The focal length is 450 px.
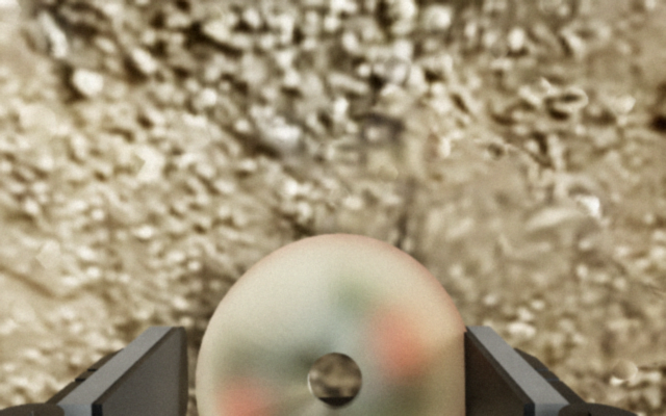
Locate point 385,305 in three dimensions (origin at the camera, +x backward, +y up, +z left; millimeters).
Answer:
(-95, -21, -11)

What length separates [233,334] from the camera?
0.313 ft

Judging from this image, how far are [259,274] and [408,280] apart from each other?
0.104 ft

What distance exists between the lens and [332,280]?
0.096 metres

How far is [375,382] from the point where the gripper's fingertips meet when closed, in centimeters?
1.3

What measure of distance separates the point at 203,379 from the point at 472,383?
0.055m

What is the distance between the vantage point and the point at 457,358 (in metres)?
0.094

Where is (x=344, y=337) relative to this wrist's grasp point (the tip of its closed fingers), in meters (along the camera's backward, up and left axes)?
(0.006, 0.009, -0.005)

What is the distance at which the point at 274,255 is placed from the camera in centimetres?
9.6

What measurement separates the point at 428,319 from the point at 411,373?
0.039 ft

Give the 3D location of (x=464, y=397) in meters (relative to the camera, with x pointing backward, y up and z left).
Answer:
(-0.094, -0.040, -0.027)

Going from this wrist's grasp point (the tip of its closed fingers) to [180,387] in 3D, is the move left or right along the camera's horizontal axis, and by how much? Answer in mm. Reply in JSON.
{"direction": "left", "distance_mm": 30}

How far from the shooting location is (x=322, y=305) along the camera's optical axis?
95 millimetres

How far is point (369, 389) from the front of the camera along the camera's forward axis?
0.094m

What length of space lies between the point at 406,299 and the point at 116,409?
0.057 meters

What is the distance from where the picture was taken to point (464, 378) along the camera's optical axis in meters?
0.094

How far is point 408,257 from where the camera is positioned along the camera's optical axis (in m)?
0.096

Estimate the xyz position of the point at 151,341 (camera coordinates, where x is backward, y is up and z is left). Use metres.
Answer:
(-0.089, -0.026, 0.036)

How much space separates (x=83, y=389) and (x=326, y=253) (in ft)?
0.161

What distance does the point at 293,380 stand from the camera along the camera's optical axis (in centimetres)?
9.5
